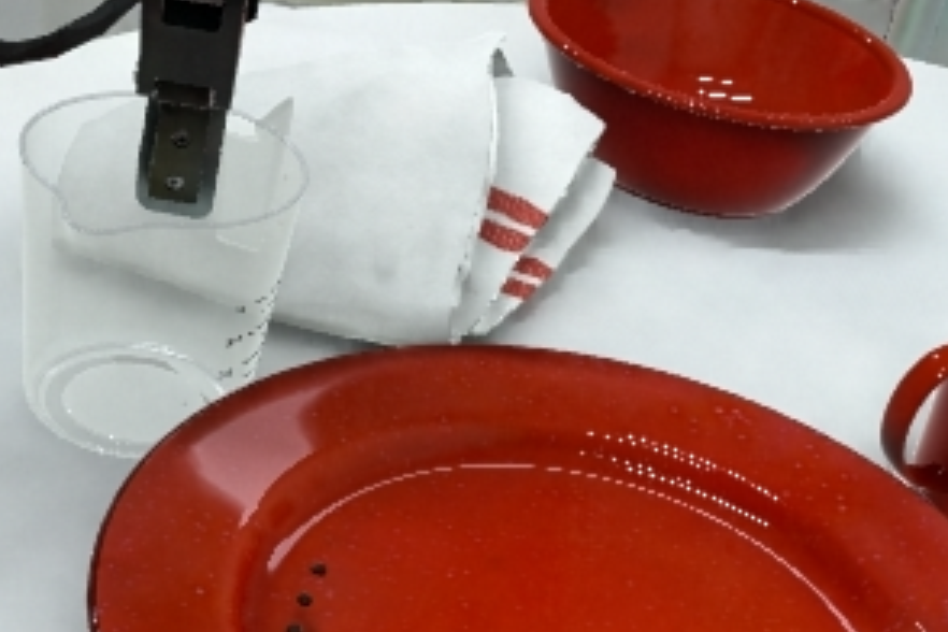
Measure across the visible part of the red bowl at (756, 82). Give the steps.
Physical span ~ 13.4 cm
Edge pixels: (545, 52), (867, 133)
Apparent span = sqrt((867 - 545)**2 + (133 - 52)**2) = 332 px
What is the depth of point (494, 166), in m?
0.696
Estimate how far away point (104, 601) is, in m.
0.466
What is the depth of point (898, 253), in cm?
79.9
